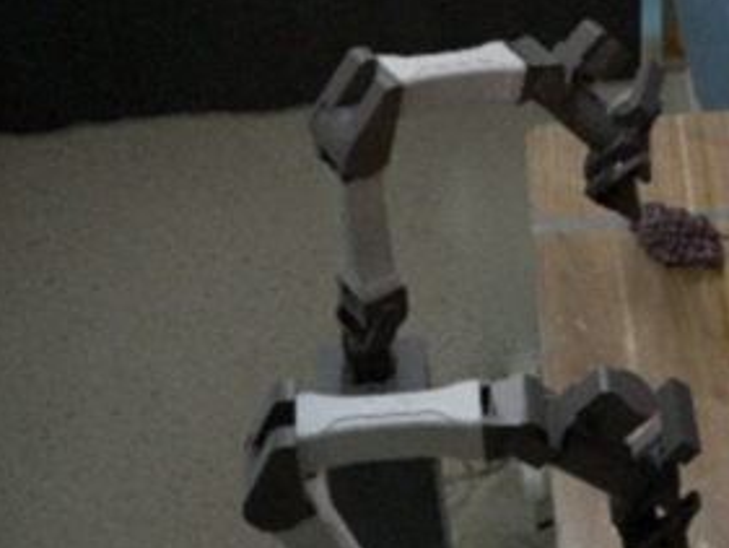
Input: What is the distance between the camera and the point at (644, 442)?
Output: It's roughly 2.18 metres from the lens.
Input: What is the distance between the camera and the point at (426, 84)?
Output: It's roughly 2.55 metres from the lens.
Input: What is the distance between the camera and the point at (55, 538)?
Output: It's roughly 3.81 metres from the lens.
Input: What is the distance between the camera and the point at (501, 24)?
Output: It's roughly 4.42 metres from the lens.
